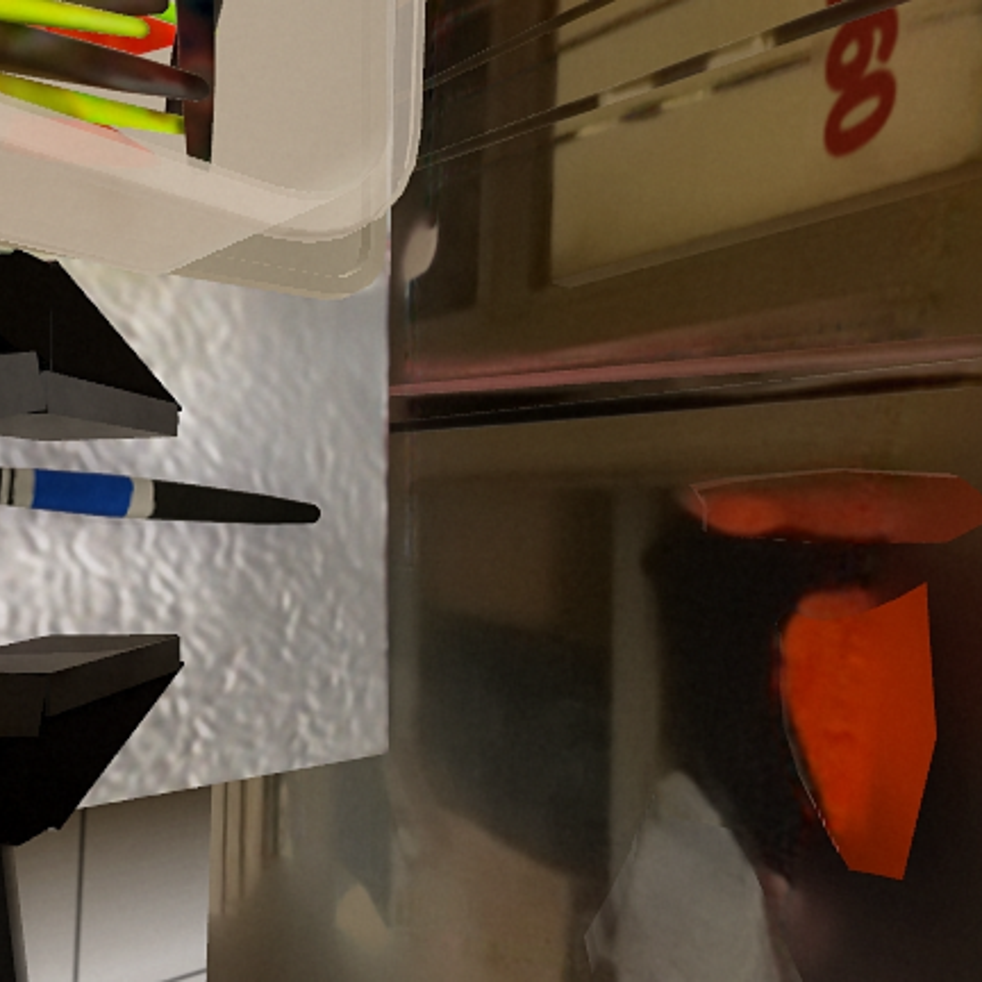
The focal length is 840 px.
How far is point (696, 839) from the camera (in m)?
0.40
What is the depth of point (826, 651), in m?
0.35
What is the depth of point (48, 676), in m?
0.12
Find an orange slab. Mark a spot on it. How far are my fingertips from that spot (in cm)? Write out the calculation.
Where the fingertips would meet: pixel (111, 537), depth ≈ 15.6 cm
Orange slab: pixel (846, 683), depth ≈ 34.1 cm
Forward = object depth - fingertip depth = 34.1 - 15.6 = 18.5 cm
Right of the fingertips ≈ 20.7 cm
Down from the fingertips ≈ 6.9 cm
Total distance = sqrt(forward^2 + right^2 + down^2) = sqrt(18.5^2 + 20.7^2 + 6.9^2) = 28.6 cm
